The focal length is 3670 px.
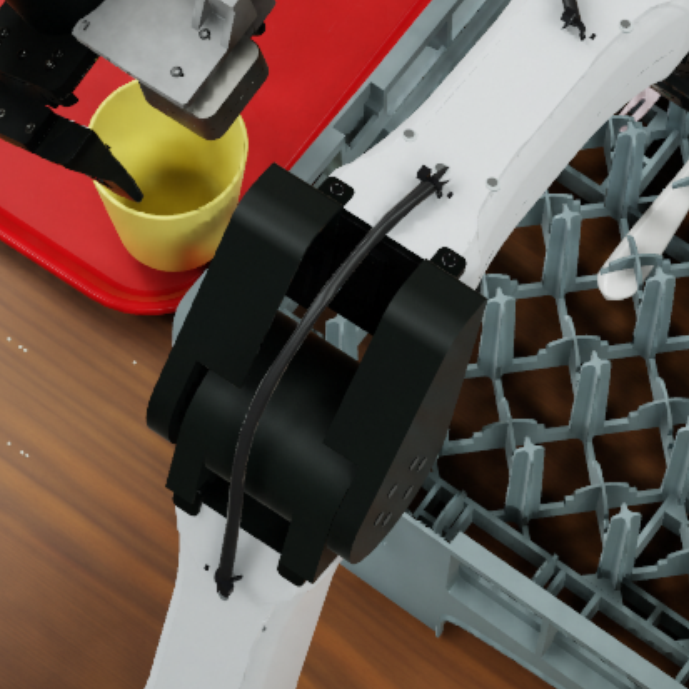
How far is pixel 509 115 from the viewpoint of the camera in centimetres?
131.1

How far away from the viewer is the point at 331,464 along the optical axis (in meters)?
1.298

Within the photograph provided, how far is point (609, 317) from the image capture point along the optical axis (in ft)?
5.809

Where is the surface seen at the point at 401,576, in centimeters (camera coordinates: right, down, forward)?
(2.6, 10.6, 168.3)

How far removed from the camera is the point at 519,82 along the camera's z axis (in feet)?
4.333

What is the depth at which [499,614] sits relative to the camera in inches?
65.14

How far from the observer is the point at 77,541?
1726 mm

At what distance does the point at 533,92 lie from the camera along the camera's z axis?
1319 millimetres

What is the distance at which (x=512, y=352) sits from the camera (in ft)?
5.671

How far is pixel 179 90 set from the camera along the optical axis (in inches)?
60.47

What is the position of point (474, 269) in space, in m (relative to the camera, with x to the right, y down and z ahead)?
(0.045, -0.026, 1.281)
